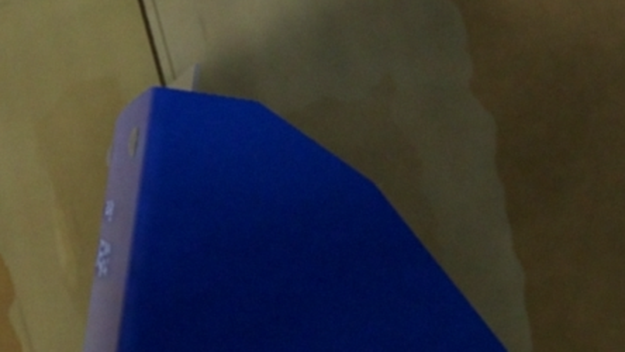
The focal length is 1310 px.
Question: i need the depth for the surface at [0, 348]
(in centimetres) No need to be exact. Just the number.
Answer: 18

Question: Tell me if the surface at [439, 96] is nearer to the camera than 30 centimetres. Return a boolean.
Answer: true

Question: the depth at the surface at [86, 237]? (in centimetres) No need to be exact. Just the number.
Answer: 18

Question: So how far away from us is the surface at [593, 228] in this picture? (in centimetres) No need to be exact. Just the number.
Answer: 19

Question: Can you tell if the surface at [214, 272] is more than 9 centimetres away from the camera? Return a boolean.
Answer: true

